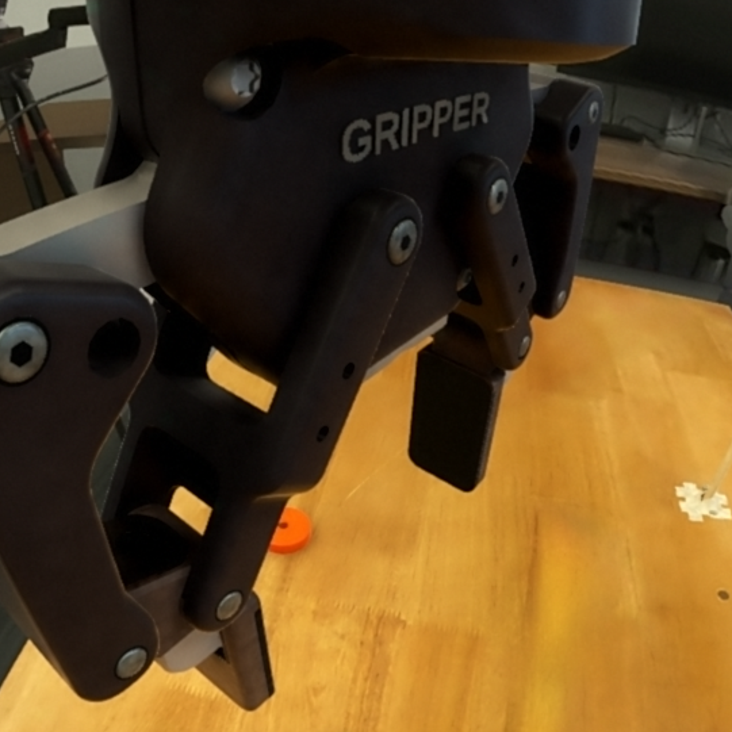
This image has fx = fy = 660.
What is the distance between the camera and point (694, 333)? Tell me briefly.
About 28.8 inches.
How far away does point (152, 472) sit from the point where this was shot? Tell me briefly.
Maybe 4.0 inches.
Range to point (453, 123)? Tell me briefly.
3.7 inches from the camera.
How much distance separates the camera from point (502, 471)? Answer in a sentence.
It's 19.7 inches away.
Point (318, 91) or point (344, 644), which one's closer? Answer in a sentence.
Point (318, 91) is closer to the camera.
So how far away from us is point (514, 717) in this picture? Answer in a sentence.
Its depth is about 12.7 inches.
